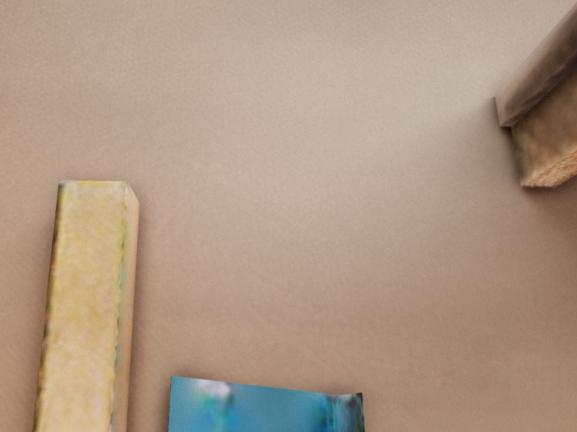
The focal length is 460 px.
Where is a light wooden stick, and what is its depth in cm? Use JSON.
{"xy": [98, 402], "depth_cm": 19.0}
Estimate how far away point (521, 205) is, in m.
0.245
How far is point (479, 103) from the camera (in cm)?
26.2
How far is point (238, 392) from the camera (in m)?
0.217
